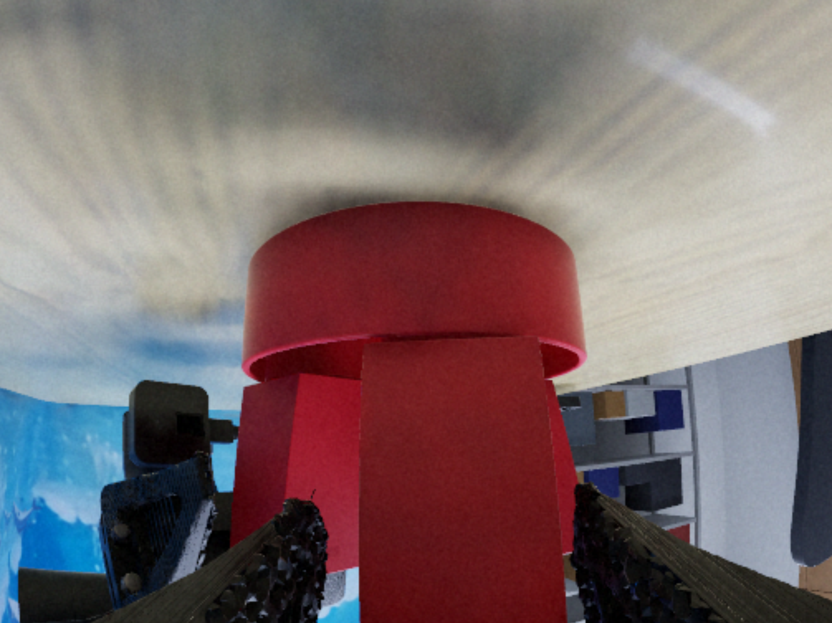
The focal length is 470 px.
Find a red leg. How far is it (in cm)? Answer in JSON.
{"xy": [478, 556], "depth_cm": 7.3}
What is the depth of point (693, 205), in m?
0.095
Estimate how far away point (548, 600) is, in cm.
7.0
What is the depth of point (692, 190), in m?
0.089
